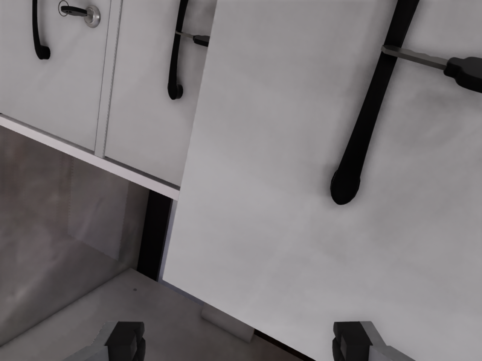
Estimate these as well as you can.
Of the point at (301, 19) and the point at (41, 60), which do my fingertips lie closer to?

The point at (301, 19).

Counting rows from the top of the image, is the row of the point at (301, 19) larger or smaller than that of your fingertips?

Smaller.

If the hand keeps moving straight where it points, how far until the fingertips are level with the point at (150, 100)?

About 247 millimetres.

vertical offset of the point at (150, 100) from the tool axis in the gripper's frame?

100 millimetres up.

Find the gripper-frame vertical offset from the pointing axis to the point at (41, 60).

149 millimetres up.

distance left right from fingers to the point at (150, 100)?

95 millimetres to the left.

